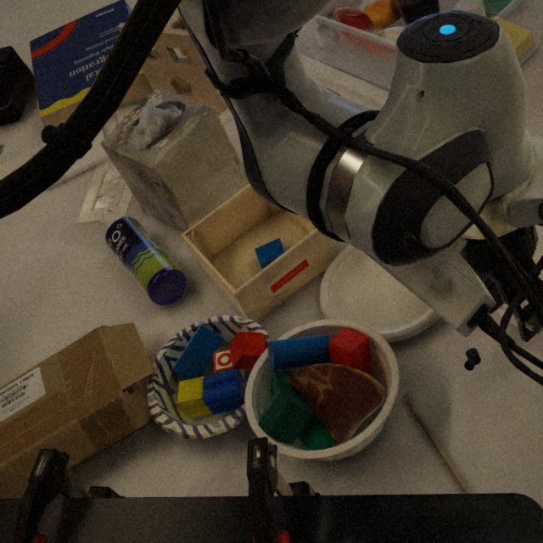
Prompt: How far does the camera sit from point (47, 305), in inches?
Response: 43.7 inches

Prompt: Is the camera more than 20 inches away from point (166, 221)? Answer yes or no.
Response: yes

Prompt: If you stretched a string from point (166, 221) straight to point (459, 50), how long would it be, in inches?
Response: 24.5 inches

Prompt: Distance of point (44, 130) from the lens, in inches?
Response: 10.0 inches

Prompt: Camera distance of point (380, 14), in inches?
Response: 48.1 inches

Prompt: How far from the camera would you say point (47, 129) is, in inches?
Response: 10.0 inches

